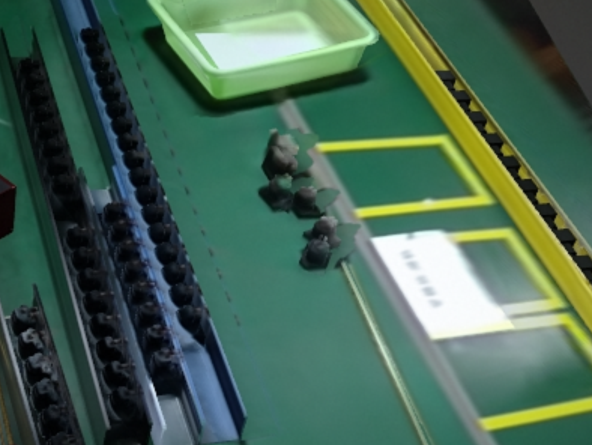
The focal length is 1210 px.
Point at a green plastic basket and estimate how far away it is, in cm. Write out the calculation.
Location: (280, 3)
Edge pixels: (172, 49), (354, 7)
Apparent span = sqrt((354 - 172)**2 + (49 - 7)**2) = 187 px
Physical span ~ 35.8 cm
Distance from the camera = focal length * physical span / apparent span = 1210 * 35.8 / 187 = 231.6 cm
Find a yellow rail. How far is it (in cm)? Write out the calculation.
Location: (421, 69)
Edge pixels: (473, 166), (509, 139)
Apparent span = sqrt((509 - 473)**2 + (166 - 139)**2) = 45 px
Physical span ~ 7.9 cm
Distance from the camera = focal length * physical span / apparent span = 1210 * 7.9 / 45 = 212.4 cm
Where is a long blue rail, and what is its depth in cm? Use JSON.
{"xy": [116, 110], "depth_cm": 194.6}
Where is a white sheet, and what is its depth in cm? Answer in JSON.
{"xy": [434, 284], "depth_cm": 189.4}
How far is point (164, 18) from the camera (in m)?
2.103
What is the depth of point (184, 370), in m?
1.576
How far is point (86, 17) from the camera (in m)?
2.225
